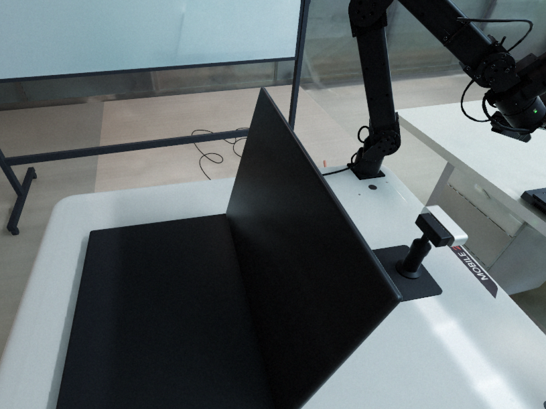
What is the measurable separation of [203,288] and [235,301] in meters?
0.056

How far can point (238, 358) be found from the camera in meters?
0.419

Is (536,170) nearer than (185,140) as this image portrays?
Yes

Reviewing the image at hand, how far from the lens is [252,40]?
1.620 meters

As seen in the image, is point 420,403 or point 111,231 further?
point 111,231

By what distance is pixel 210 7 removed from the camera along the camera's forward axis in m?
1.472

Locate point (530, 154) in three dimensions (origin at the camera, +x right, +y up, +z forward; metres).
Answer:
(0.672, 0.129, 0.933)

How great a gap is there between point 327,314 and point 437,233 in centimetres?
28.7

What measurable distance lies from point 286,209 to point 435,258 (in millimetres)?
370

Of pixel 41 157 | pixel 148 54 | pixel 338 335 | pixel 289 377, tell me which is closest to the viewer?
pixel 338 335

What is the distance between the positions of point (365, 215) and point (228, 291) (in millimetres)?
343

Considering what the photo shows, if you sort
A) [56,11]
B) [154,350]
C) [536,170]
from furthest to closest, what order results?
[56,11] → [536,170] → [154,350]

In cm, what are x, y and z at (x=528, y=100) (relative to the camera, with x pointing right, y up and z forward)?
(45.6, 18.6, 64.4)

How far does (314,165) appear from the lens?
344 millimetres

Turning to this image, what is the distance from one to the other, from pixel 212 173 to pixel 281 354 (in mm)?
1772

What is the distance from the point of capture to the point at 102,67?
1457 millimetres

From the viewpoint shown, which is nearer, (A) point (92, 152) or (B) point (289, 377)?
(B) point (289, 377)

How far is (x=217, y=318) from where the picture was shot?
46.0 centimetres

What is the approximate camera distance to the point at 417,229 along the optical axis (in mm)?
669

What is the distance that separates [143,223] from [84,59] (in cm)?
118.7

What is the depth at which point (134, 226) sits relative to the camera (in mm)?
590

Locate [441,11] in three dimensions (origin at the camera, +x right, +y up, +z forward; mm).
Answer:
(280, 323, 596)

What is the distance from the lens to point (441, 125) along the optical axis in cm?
103.8
